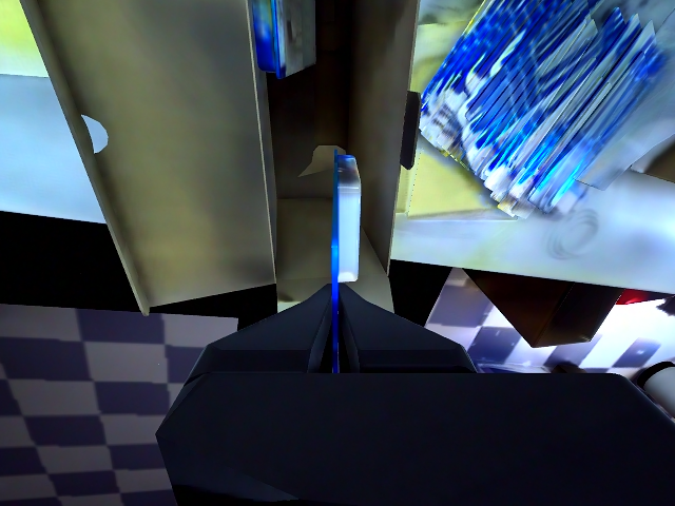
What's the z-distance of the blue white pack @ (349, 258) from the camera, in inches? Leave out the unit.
7.1
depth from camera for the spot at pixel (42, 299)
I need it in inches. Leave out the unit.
44.6
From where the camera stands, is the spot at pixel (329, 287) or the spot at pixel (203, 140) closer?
spot at pixel (329, 287)
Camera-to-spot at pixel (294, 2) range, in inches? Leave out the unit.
8.3
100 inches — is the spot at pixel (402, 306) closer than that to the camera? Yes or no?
yes
